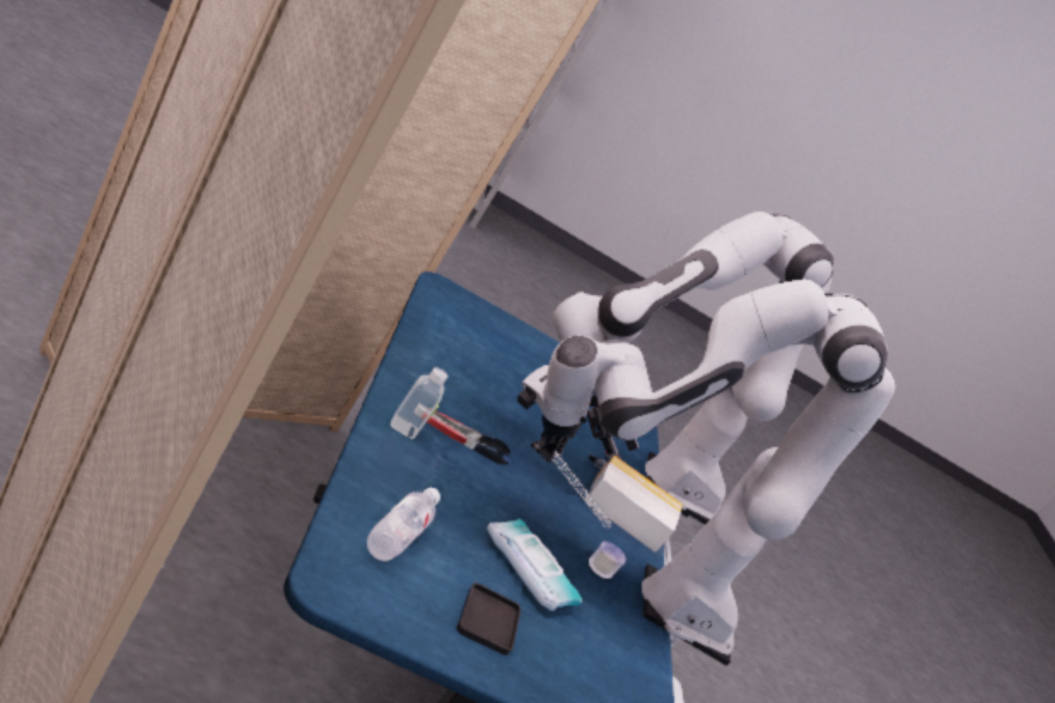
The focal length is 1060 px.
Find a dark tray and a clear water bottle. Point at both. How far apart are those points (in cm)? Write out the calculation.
Dark tray: at (480, 608), depth ≈ 183.7 cm
Clear water bottle: at (417, 512), depth ≈ 183.8 cm
Difference across the image ≈ 19.9 cm
Depth difference = 183.8 - 183.7 = 0.1 cm
Straight-line distance = √(difference across the image² + depth difference²) = √(19.9² + 0.1²) = 19.9 cm
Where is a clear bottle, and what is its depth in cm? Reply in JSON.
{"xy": [413, 413], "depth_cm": 209.4}
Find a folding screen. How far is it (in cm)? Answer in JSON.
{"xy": [248, 229], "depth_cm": 99.7}
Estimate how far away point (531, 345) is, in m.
2.77
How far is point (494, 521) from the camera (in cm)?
206.7
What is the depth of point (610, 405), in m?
1.83
